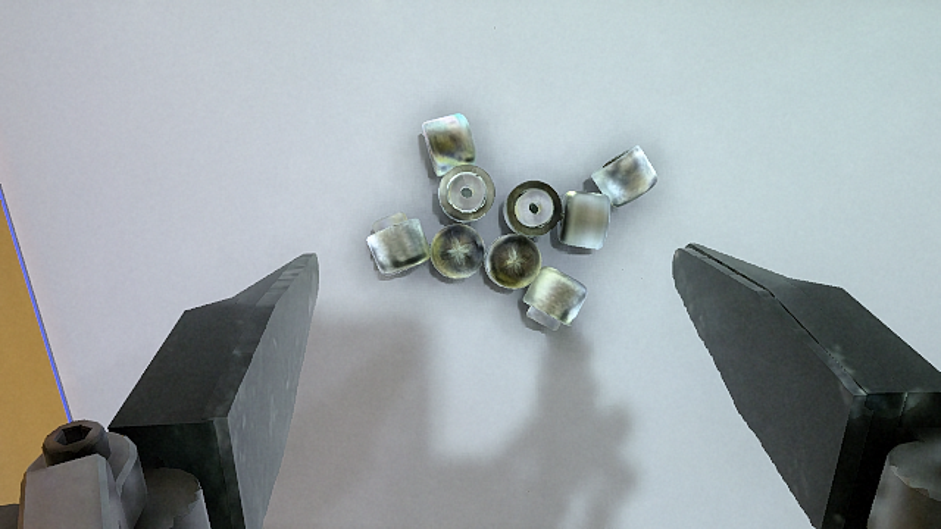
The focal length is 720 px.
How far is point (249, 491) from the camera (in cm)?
8.3
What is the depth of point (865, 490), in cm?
8.5
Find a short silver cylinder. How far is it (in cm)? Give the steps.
Pixel: (443, 138)
Opposite edges: (441, 117), (457, 166)
Apparent span = √((457 - 441)² + (166 - 117)²) = 52 px
Real span ≈ 1.3 cm
Distance from the camera = focal length × real span / apparent span = 720 × 1.3 / 52 = 18.0 cm
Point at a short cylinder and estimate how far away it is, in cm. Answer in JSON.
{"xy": [471, 178], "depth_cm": 18.7}
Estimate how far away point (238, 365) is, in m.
0.085
